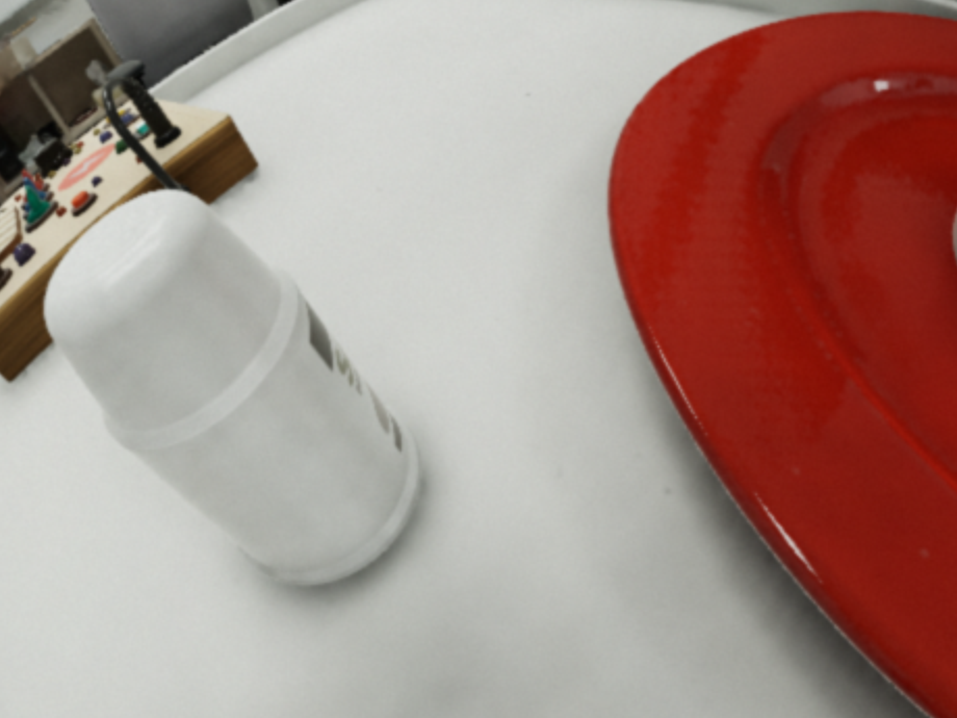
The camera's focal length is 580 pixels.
A gripper closing on the white small bottle at (169,346) needs an opening of about 36 mm.
The depth of the white small bottle at (169,346) is 69 mm.
